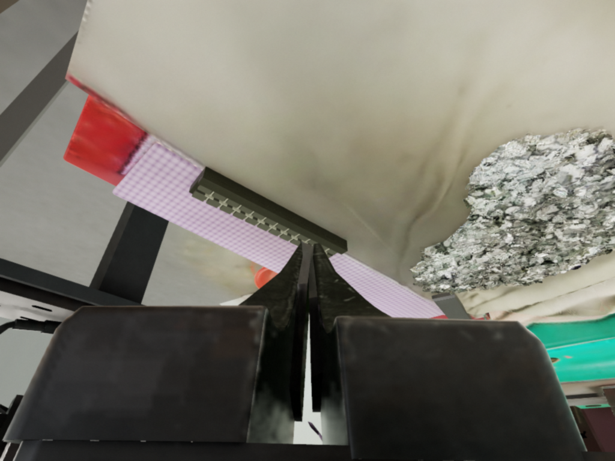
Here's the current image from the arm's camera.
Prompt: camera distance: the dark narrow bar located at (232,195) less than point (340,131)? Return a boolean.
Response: false

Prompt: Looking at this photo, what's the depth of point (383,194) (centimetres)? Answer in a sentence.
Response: Along the camera's viewing axis, point (383,194) is 17.1 cm out.

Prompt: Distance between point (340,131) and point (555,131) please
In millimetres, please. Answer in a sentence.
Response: Taking depth into account, point (340,131) and point (555,131) are 88 mm apart.

